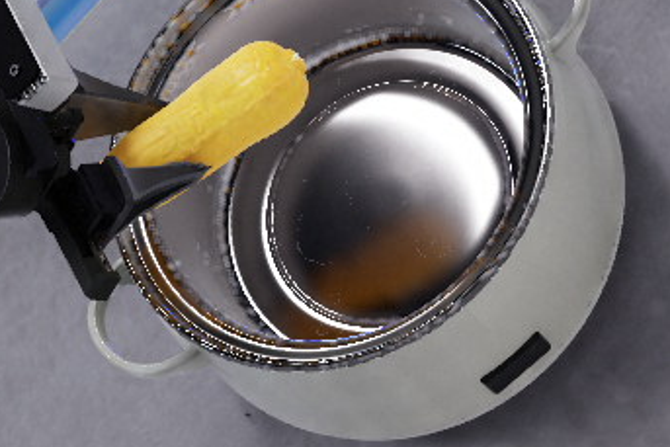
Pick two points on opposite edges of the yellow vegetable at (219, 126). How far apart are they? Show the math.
True size ≈ 4.1 cm
Edges: (189, 85), (239, 153)
Size in pixels = √((239 − 189)² + (153 − 85)²) = 84 px
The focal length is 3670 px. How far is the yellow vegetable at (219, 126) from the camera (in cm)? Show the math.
Depth = focal length × true size ÷ size in pixels = 3670 × 4.1 ÷ 84 = 179.1 cm
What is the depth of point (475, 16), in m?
1.861
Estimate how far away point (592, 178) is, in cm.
183.6
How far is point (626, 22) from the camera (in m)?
1.957
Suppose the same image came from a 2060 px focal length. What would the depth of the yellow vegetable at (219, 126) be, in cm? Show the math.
Depth = focal length × true size ÷ size in pixels = 2060 × 4.1 ÷ 84 = 100.5 cm
